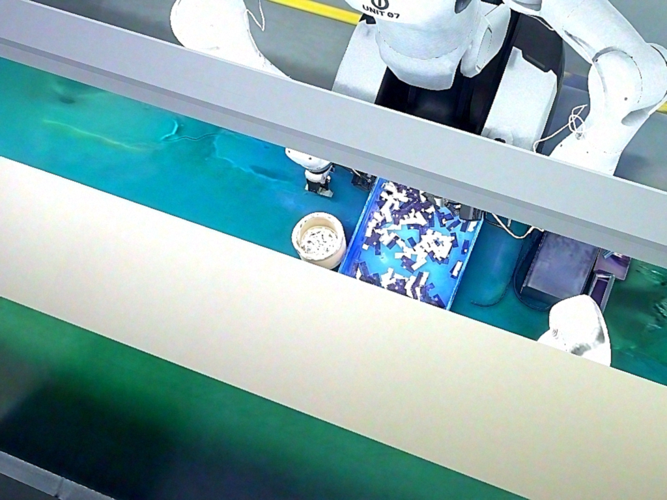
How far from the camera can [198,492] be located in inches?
76.23

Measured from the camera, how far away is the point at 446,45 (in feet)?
6.357

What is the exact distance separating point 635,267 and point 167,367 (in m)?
1.024

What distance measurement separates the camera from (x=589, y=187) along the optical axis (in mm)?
1057

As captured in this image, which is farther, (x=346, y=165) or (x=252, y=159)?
(x=252, y=159)

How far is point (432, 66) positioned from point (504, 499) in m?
0.922

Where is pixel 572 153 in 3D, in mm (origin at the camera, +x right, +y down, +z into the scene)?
(414, -166, 1594)

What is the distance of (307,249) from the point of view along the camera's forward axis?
1.984 m

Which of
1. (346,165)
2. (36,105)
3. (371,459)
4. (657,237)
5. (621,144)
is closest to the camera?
(657,237)

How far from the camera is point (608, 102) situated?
1472 mm

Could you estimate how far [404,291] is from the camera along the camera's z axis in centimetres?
196.2

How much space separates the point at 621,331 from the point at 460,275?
13.61 inches

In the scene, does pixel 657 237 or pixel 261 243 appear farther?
pixel 261 243

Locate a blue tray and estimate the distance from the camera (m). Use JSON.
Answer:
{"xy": [438, 275], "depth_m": 1.965}

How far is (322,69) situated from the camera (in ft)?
9.944

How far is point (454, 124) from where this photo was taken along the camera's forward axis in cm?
260.8

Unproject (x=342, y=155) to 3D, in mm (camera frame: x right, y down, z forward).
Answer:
(11, -115, 1131)

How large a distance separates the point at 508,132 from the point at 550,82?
0.208 metres
